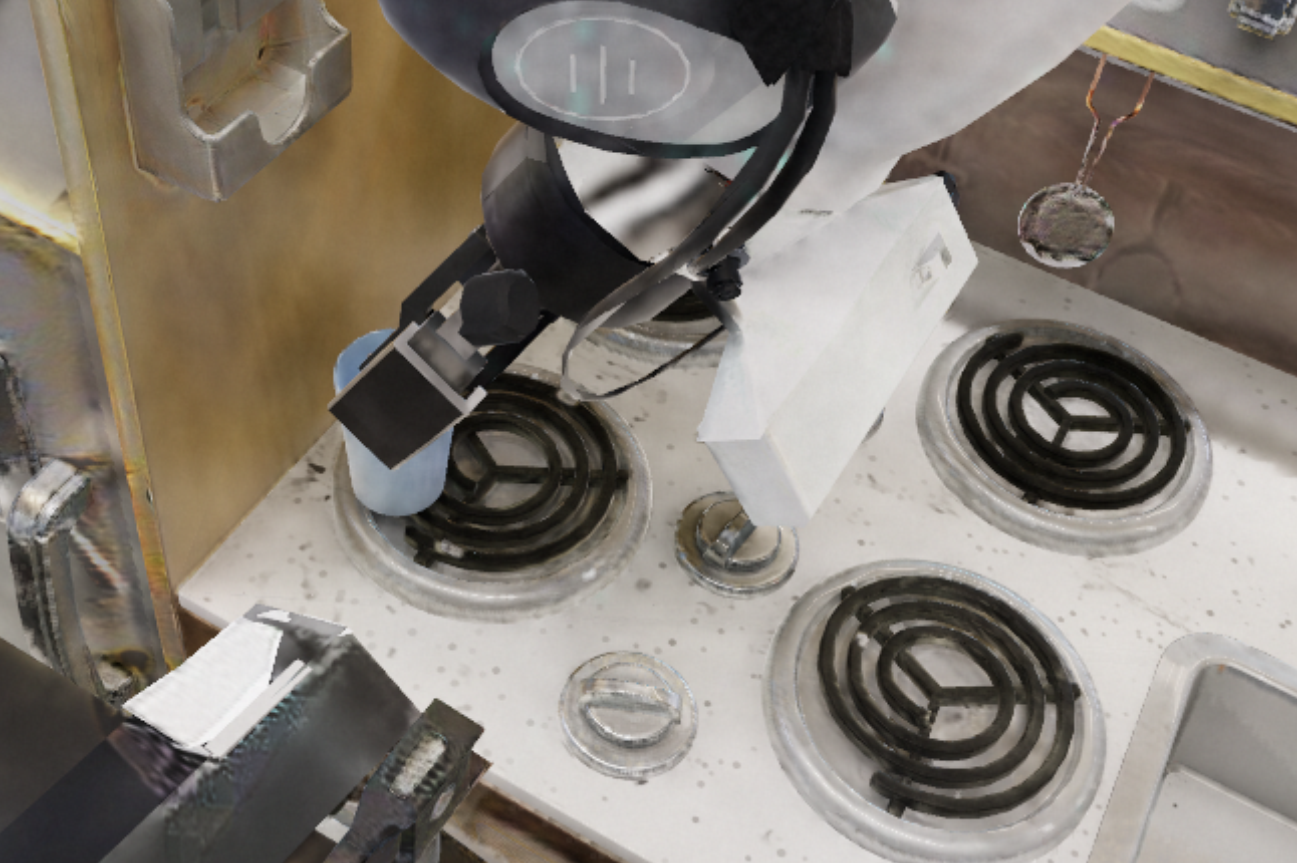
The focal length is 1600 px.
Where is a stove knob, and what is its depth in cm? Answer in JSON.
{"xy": [637, 711], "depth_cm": 60.3}
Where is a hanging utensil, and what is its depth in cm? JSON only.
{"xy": [1075, 209], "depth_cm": 72.0}
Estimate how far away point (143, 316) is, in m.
0.53
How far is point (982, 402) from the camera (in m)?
0.73
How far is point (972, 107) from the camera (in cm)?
37.8
